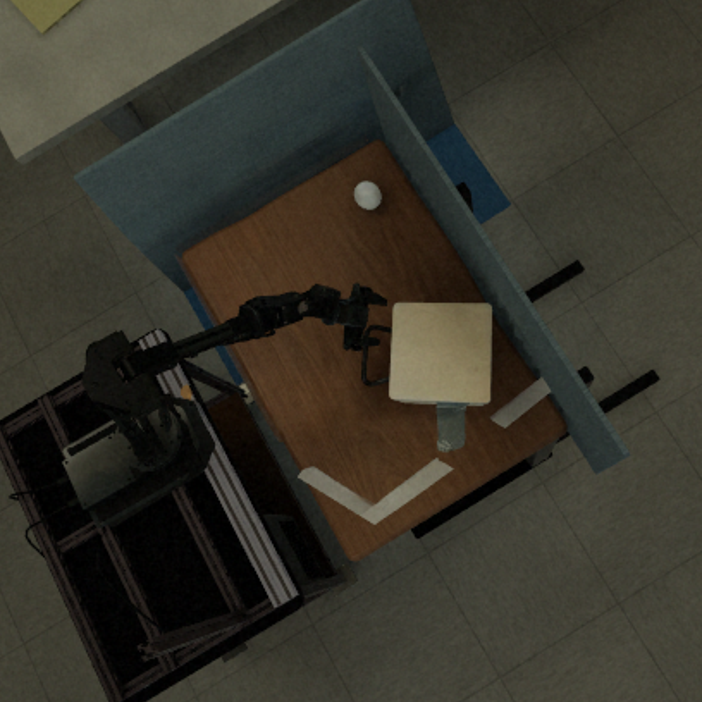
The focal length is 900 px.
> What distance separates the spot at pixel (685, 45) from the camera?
Approx. 217 centimeters
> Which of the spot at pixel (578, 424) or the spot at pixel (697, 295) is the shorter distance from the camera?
The spot at pixel (578, 424)
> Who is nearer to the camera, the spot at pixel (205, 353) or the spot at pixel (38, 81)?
The spot at pixel (38, 81)
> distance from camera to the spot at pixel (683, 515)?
Approx. 196 centimeters
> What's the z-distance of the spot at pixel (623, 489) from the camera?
Approx. 200 centimeters
